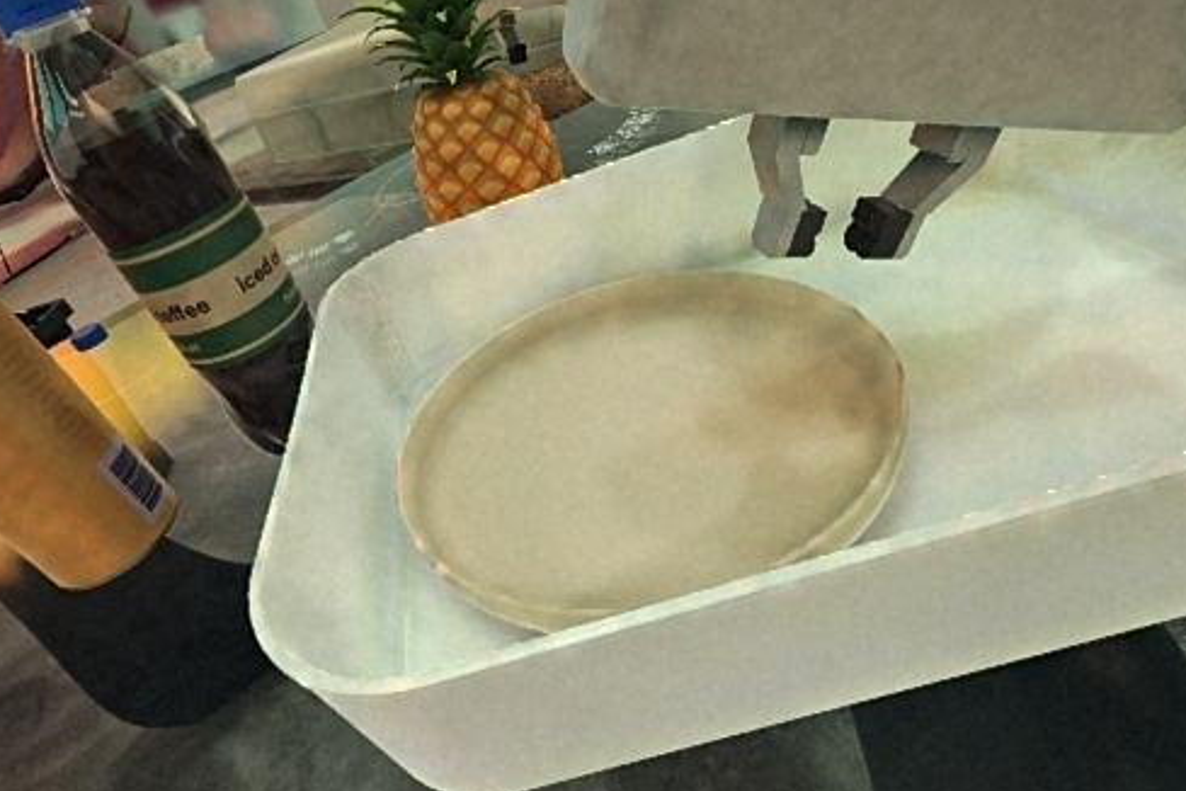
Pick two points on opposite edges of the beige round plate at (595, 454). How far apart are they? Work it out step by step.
Actual size ≈ 19.6 cm
Edge pixels: (397, 511), (901, 366)
Apparent size = √((901 - 397)² + (511 - 366)²) = 524 px
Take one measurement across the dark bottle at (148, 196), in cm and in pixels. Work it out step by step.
Actual size ≈ 6.1 cm
Edge pixels: (94, 237), (215, 147)
Apparent size = √((215 - 94)² + (237 - 147)²) = 151 px
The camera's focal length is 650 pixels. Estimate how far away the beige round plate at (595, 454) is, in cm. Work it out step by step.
Depth = focal length · actual size / apparent size = 650 · 19.6 / 524 = 24.3 cm
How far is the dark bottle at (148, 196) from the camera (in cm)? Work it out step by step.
Depth = focal length · actual size / apparent size = 650 · 6.1 / 151 = 26.3 cm
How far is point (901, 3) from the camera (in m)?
0.17
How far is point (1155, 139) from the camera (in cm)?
25.6
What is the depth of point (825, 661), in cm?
15.0
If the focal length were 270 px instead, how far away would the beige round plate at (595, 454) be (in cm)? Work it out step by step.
Depth = focal length · actual size / apparent size = 270 · 19.6 / 524 = 10.1 cm
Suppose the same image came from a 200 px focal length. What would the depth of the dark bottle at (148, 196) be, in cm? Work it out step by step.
Depth = focal length · actual size / apparent size = 200 · 6.1 / 151 = 8.1 cm
